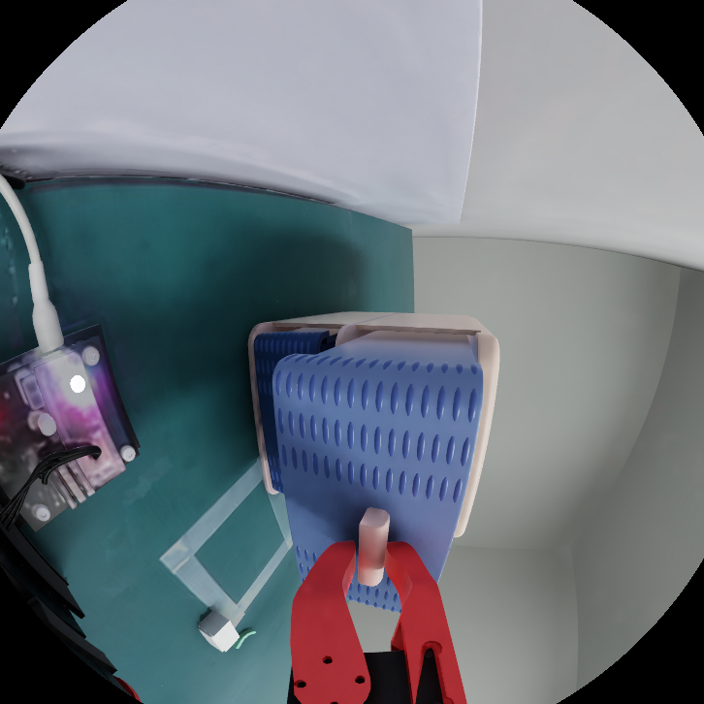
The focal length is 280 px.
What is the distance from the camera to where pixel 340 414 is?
8.6 centimetres

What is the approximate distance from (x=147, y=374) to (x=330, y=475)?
0.308 ft

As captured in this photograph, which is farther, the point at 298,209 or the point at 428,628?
the point at 298,209

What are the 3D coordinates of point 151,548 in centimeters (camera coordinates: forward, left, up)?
(9.8, 10.5, -10.4)

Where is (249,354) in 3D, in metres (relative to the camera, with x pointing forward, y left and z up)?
(0.176, 0.066, -0.002)

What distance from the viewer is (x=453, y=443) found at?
0.242 feet

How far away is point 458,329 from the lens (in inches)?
5.93

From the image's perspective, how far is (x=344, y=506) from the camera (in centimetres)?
9.3

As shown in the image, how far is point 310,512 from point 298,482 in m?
0.015

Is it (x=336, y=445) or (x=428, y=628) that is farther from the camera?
(x=336, y=445)

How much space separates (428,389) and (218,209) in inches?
5.82

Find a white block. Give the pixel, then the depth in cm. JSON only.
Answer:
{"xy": [222, 630], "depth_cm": 11.3}

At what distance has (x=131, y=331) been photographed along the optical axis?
0.098 m

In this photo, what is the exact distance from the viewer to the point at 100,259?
7.9cm

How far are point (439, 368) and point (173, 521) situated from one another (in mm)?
156

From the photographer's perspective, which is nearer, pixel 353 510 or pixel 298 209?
pixel 353 510

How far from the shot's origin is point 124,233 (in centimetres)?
8.7

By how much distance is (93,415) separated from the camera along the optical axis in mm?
72
